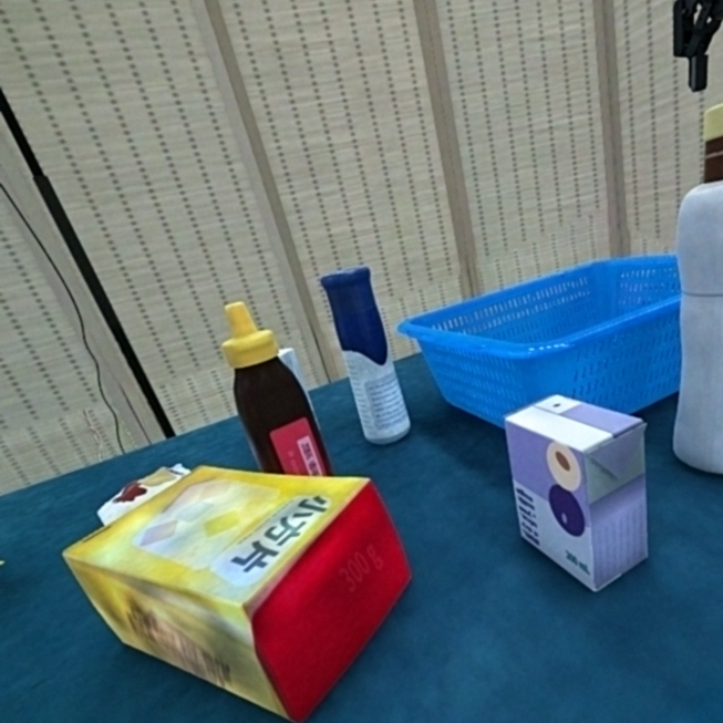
Q1. will need to grip the drink carton at (572, 461), how wide is it
(Unit: m) Just the number.
A1. 0.074

Q2. How far do you reckon the dark brown squeeze bottle at (259, 393) is from the drink carton at (572, 461) in m? Just the number.
A2. 0.239

Q3. From where this photo was taken, how far away is the blue basket in m? Just the number.
A3. 0.357

